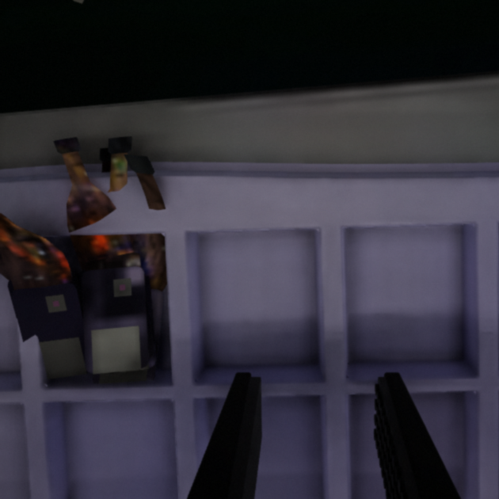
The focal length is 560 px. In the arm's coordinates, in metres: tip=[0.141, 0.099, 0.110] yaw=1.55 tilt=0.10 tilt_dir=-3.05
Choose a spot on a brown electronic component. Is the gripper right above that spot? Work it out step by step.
Brown electronic component: at (88, 197)
Spot straight below the gripper: (316, 352)
Error right in the image: about -0.078 m
Error up in the image: about 0.059 m
Image right, in the arm's axes = (cos(yaw), sin(yaw)) = (cos(1.55), sin(1.55)) = (0.021, 1.000)
Image up, in the arm's axes = (-sin(yaw), cos(yaw)) = (-1.000, 0.021)
Move = error right * image right + error up * image up = -0.078 * (0.021, 1.000) + 0.059 * (-1.000, 0.021) = (-0.061, -0.077) m
Target = tip + move = (0.141, 0.099) + (-0.061, -0.077) = (0.080, 0.022) m
Length of the move = sqrt((-0.061)^2 + (-0.077)^2) = 0.098 m
Lined up (within 0.02 m)? 0.098 >= 0.02, so no
